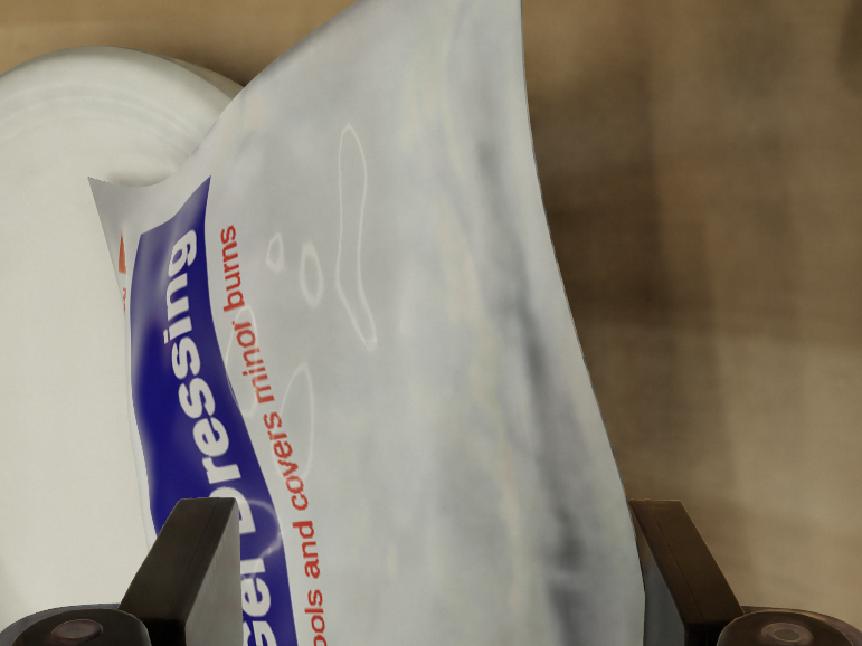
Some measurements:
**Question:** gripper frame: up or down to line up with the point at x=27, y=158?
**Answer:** up

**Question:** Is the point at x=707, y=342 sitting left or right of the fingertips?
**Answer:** right

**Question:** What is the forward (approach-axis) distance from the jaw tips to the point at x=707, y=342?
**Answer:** 4.3 cm

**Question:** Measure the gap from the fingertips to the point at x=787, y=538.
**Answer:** 6.2 cm

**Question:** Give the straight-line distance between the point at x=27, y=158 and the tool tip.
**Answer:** 15.0 cm

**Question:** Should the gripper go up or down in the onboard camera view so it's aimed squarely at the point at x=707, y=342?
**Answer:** up

